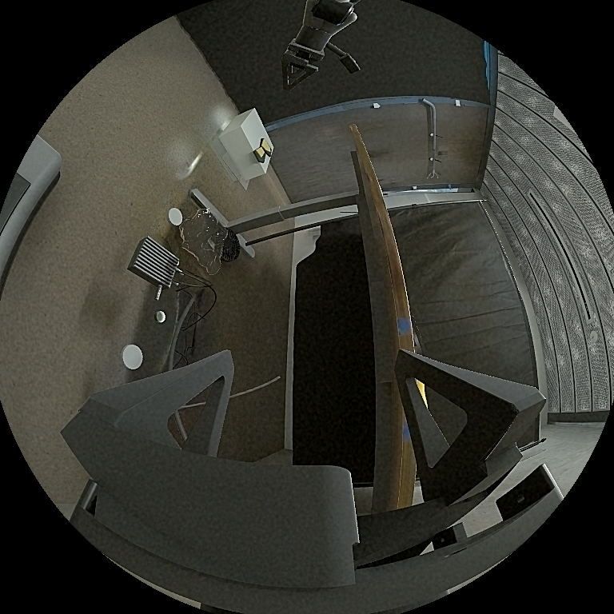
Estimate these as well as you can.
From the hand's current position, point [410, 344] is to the right.
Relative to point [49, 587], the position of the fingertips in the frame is higher.
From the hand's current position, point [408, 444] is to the right.
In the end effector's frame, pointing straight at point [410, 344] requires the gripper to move down.
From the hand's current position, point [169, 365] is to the left.
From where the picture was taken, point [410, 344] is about 323 mm away.
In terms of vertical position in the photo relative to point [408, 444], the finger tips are further up.
